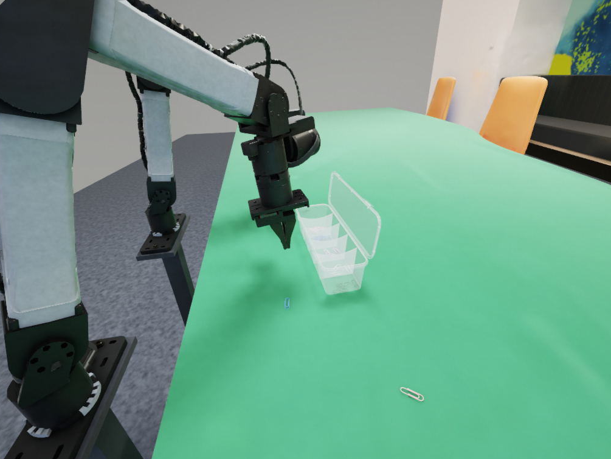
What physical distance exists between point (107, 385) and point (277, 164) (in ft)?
1.260

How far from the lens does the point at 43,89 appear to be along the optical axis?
0.710 ft

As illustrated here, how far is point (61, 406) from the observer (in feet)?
1.017

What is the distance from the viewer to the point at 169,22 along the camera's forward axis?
0.973ft

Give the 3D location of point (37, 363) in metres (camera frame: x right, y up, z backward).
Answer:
(-0.264, -0.131, -0.273)

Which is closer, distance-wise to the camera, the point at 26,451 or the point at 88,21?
the point at 88,21

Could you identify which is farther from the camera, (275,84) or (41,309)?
(275,84)

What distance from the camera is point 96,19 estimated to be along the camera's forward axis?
0.234 meters

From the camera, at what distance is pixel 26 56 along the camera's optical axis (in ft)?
0.673

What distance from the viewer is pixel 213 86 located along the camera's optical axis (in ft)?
1.088

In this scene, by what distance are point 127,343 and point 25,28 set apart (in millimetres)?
403

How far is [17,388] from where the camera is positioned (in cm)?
28.7

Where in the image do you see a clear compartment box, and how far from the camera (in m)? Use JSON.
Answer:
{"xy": [338, 247], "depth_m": 0.603}

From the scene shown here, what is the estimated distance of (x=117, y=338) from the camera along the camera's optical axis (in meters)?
0.429

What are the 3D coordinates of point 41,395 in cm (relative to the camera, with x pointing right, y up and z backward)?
(-27.0, -16.9, -28.4)

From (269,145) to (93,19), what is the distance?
9.07 inches

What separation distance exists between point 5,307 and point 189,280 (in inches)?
21.86

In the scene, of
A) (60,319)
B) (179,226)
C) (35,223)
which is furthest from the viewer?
(179,226)
